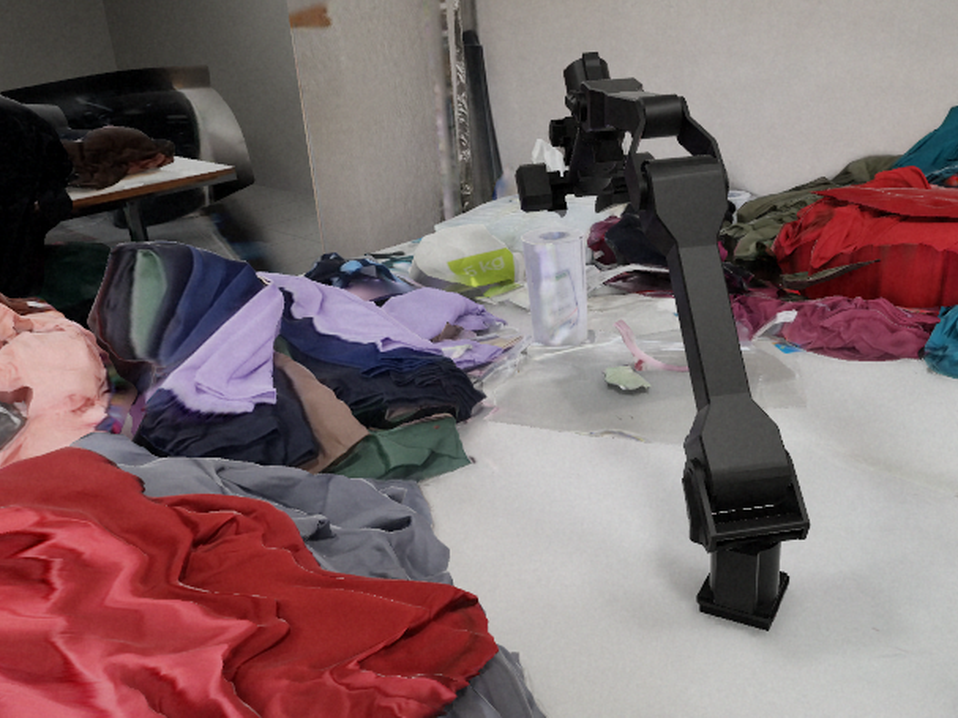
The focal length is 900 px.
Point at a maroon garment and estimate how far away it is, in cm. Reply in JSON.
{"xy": [853, 329], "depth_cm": 123.8}
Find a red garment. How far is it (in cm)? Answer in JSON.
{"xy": [919, 199], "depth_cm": 124.3}
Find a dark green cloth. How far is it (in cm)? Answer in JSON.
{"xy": [437, 447], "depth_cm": 102.2}
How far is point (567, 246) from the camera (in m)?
1.273
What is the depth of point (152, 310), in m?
1.084
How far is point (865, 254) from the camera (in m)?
1.261
